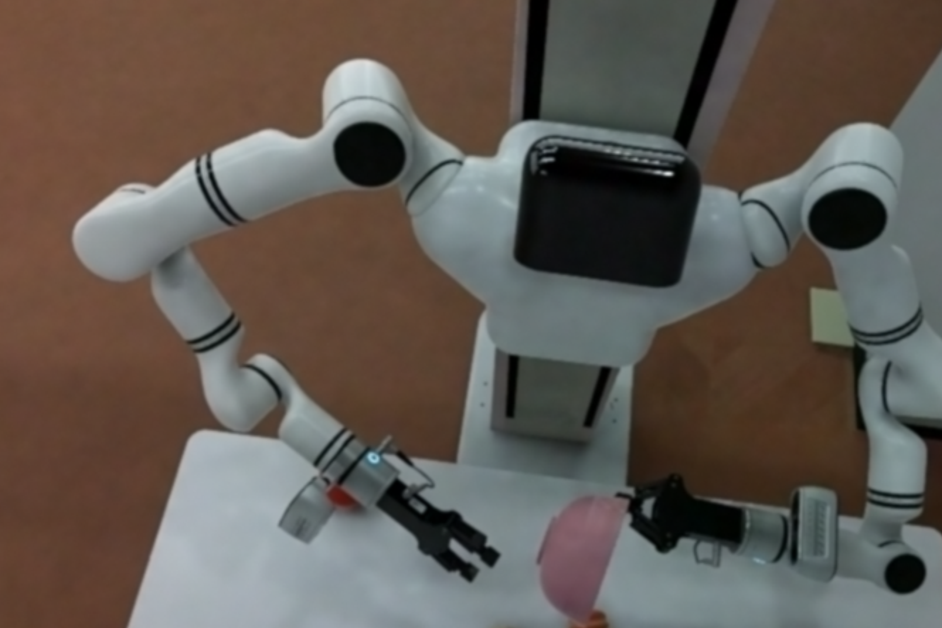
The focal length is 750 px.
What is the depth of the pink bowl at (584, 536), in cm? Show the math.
Actual size ≈ 12.9 cm
Opposite edges: (556, 609), (595, 494)
Apparent size = √((595 − 556)² + (609 − 494)²) = 121 px
Distance = focal length × actual size ÷ apparent size = 750 × 12.9 ÷ 121 = 80.0 cm
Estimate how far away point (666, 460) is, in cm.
199.7
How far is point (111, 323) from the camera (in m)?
2.07
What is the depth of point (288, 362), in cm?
205.2
